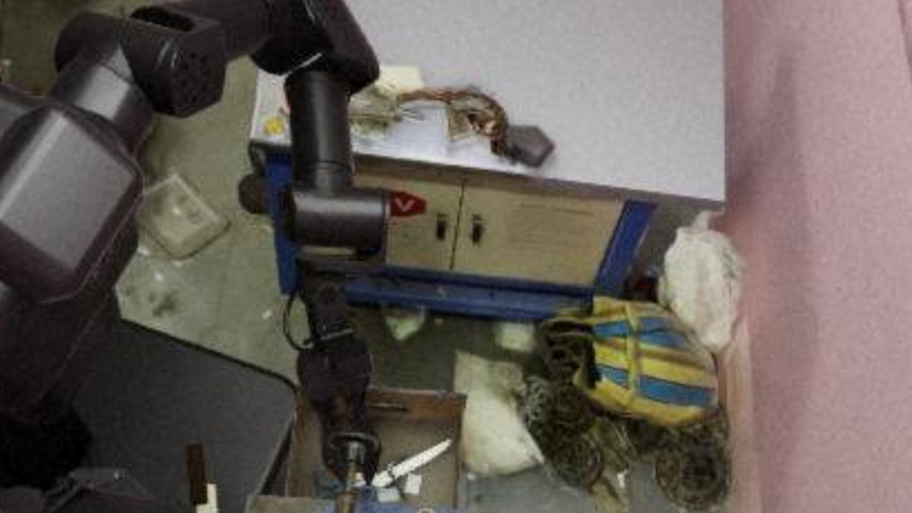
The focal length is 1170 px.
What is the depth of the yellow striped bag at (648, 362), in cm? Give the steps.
Physical size ≈ 36.2 cm
Edges: (544, 337), (717, 379)
Size in pixels = √((717 - 544)² + (379 - 337)²) = 178 px
Distance = focal length × physical size / size in pixels = 1170 × 36.2 / 178 = 237.9 cm
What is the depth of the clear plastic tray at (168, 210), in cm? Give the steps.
Physical size ≈ 14.0 cm
Edges: (154, 240), (200, 194)
Size in pixels = √((200 - 154)² + (240 - 194)²) = 65 px
Distance = focal length × physical size / size in pixels = 1170 × 14.0 / 65 = 252.0 cm
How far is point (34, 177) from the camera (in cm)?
95.0
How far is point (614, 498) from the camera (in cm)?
233.3
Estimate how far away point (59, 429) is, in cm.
177.1
